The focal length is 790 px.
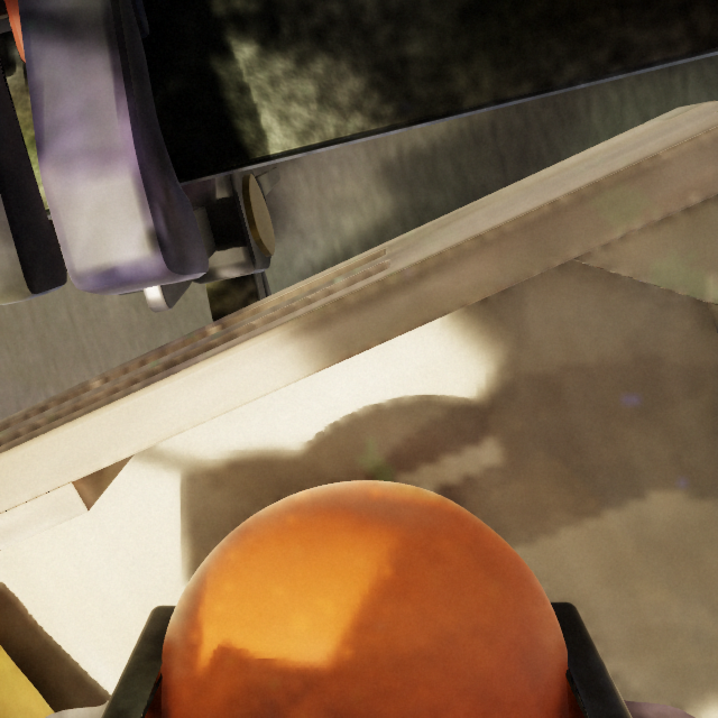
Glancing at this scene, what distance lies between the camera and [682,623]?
184mm

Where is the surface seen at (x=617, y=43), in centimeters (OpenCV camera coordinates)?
(6.4, -7.8, 19.5)

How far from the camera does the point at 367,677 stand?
0.108 meters

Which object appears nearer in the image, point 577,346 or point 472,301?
point 472,301

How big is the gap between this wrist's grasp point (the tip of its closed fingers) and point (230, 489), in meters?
0.043

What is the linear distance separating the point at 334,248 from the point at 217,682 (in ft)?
3.722

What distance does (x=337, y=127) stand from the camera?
0.200 meters

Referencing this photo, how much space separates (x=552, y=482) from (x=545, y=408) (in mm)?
17

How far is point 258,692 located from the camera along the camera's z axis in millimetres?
111

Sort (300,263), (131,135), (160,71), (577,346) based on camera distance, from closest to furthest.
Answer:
(131,135) < (577,346) < (160,71) < (300,263)

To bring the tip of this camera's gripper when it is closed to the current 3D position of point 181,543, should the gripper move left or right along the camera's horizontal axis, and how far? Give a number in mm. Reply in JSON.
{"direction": "left", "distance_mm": 41}

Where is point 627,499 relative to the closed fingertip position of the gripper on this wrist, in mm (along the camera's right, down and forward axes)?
(59, -22, 19)

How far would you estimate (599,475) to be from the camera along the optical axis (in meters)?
0.176

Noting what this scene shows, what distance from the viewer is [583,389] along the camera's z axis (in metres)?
0.171

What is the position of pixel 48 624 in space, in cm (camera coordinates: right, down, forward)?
(-7.3, 6.2, 18.6)

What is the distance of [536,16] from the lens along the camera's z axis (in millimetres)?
194

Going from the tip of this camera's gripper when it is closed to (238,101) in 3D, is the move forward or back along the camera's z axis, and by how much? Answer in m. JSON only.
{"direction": "forward", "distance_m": 0.040}

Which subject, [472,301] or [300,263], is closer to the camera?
[472,301]

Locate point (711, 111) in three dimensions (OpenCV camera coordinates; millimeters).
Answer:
(57, -40, 128)

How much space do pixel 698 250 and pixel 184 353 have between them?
8.5 centimetres

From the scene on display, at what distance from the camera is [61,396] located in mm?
164

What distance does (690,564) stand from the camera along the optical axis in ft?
0.593

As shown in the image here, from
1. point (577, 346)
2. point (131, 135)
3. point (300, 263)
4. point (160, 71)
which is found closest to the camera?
point (131, 135)

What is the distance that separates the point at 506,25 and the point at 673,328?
0.086 metres

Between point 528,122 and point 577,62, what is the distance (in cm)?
104.4

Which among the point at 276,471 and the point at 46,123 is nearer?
the point at 46,123
